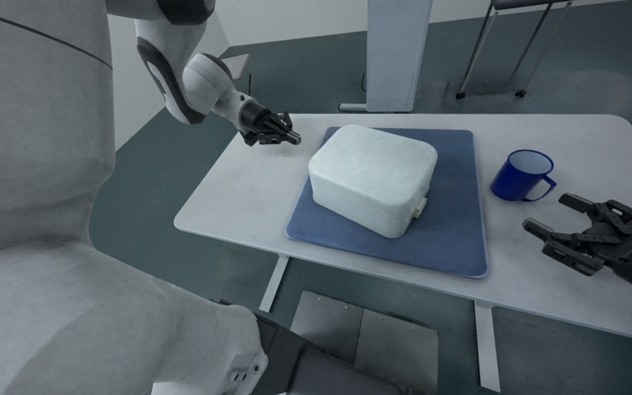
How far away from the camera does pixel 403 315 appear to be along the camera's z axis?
108.1cm

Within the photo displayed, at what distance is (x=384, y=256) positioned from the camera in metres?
0.483

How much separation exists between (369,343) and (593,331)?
897 mm

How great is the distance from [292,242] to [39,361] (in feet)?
1.513

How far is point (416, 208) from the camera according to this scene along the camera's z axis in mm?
507

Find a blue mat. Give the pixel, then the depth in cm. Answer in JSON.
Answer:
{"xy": [431, 242], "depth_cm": 48.0}

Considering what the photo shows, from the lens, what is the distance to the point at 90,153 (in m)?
0.153

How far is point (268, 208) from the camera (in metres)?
0.634

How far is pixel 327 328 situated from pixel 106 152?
3.619 feet

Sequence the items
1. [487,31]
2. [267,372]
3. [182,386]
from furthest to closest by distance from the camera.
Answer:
[487,31], [267,372], [182,386]

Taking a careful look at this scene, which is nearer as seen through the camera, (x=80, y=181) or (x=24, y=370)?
(x=24, y=370)

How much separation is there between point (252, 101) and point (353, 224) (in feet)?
1.427

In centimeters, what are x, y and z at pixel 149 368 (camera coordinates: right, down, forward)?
(-11.0, 11.3, 13.9)

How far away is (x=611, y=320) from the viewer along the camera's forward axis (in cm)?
37.9

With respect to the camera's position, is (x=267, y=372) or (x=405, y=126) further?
(x=405, y=126)

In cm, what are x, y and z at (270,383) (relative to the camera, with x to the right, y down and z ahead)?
(-10.5, 42.2, 49.3)

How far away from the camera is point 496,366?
90.5 centimetres

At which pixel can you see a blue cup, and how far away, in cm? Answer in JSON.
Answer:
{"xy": [522, 179], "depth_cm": 47.8}

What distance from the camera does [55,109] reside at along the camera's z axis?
13.2 cm

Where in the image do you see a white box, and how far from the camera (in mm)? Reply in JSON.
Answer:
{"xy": [370, 160], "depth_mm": 492}
